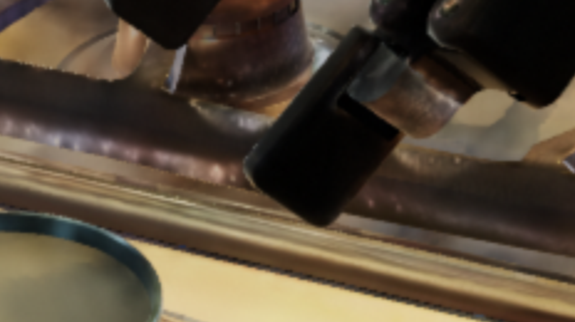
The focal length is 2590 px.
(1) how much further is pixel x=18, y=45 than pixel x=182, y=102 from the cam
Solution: About 0.202 m
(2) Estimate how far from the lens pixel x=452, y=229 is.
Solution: About 0.727 m
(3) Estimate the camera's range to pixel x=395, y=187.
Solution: About 0.729 m
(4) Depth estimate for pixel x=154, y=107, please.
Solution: About 0.760 m
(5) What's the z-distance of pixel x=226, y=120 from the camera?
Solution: About 0.751 m
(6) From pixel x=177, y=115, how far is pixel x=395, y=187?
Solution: About 0.071 m
